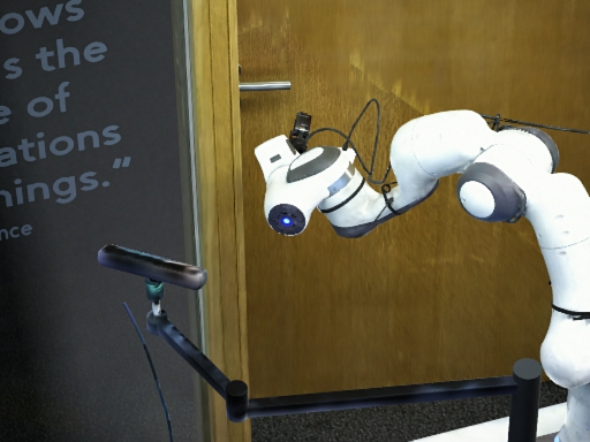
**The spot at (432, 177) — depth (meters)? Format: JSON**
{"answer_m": 4.04}

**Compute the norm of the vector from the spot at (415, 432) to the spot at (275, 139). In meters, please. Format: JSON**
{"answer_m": 1.19}

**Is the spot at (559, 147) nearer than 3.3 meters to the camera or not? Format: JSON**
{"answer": false}

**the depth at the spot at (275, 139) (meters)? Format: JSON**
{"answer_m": 4.28}

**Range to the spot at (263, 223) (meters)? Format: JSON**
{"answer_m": 4.92}

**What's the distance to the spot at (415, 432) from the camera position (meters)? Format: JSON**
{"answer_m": 5.25}

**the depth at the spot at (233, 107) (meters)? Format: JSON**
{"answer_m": 4.28}

